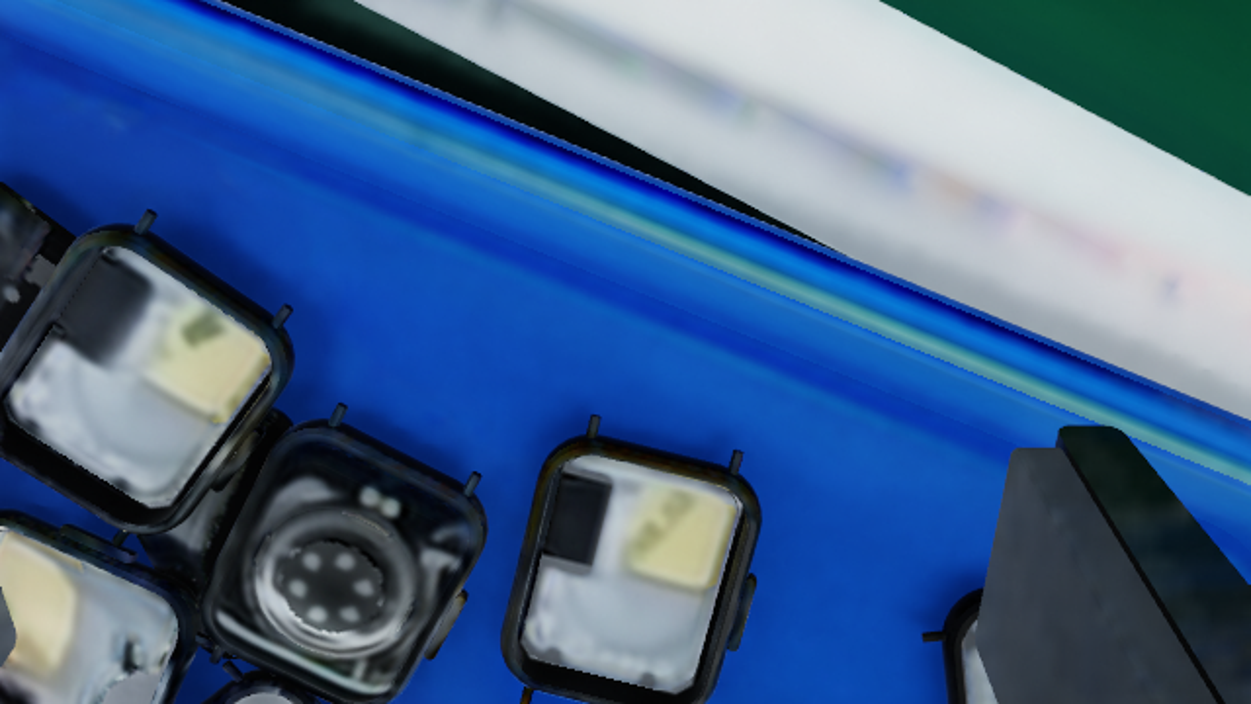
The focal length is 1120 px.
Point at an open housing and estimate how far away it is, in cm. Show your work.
Pixel: (161, 388)
Opposite edges: (31, 306), (248, 457)
Size in pixels = sqrt((248 - 31)^2 + (457 - 306)^2) = 264 px
Real size ≈ 3.7 cm
Distance from the camera = focal length * real size / size in pixels = 1120 * 3.7 / 264 = 15.7 cm
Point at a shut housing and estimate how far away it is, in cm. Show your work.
Pixel: (366, 550)
Opposite edges: (238, 514), (455, 620)
Size in pixels = sqrt((455 - 238)^2 + (620 - 514)^2) = 242 px
Real size ≈ 3.7 cm
Distance from the camera = focal length * real size / size in pixels = 1120 * 3.7 / 242 = 17.1 cm
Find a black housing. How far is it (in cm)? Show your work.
Pixel: (675, 583)
Opposite edges: (520, 549), (750, 605)
Size in pixels = sqrt((750 - 520)^2 + (605 - 549)^2) = 237 px
Real size ≈ 3.7 cm
Distance from the camera = focal length * real size / size in pixels = 1120 * 3.7 / 237 = 17.5 cm
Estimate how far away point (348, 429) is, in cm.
16.9
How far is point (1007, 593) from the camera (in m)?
0.075
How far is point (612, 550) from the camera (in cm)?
17.9
